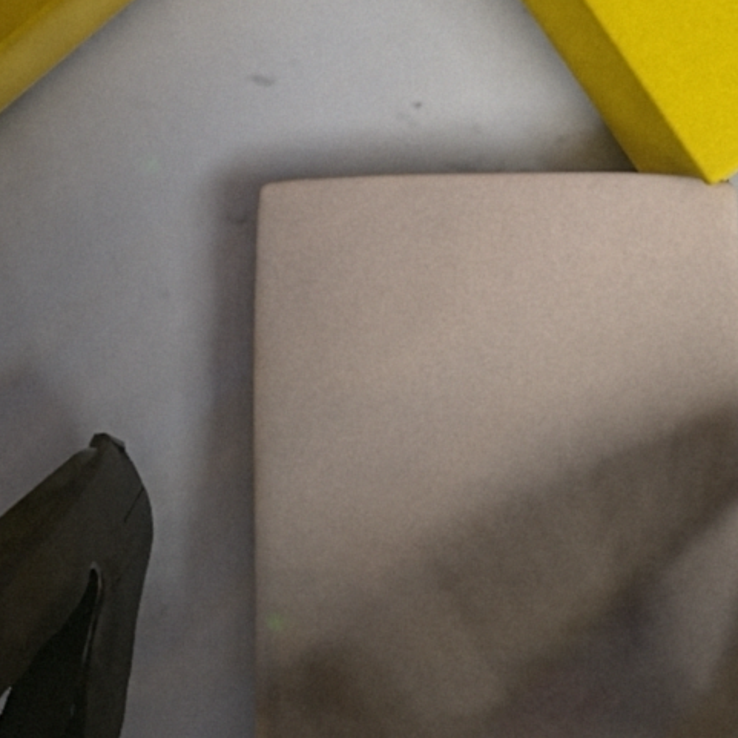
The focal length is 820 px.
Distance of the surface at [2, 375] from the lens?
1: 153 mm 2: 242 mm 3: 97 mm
1: 153 mm
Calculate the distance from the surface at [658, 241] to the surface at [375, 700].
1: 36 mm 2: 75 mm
2: 75 mm
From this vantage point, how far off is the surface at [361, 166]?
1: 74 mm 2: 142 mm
2: 142 mm
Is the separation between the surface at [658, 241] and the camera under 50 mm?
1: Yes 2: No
2: No
